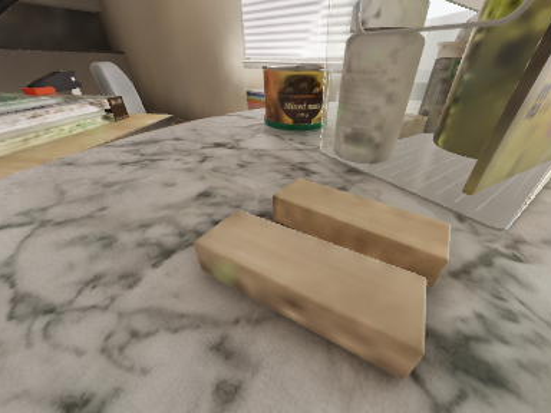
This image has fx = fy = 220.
[INFO] closest between the wooden block at (273,271) and the clear container at (444,105): wooden block
[INFO] depth of point (171,151) (cm): 20.9
[INFO] point (485,271) z-depth (cm): 8.2
[INFO] depth order point (22,240) vs point (65,320) - farther: point (22,240)
